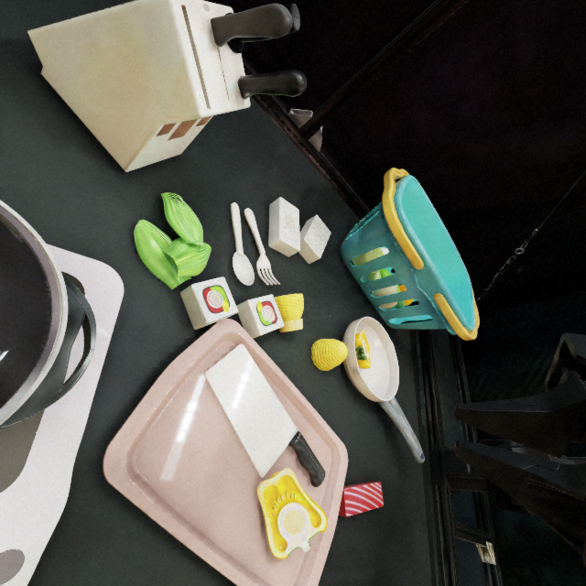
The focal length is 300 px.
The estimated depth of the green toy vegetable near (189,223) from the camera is 27.0 cm.
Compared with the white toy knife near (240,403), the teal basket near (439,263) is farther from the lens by 30.1 cm.
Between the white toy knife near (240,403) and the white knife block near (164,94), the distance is 24.6 cm.
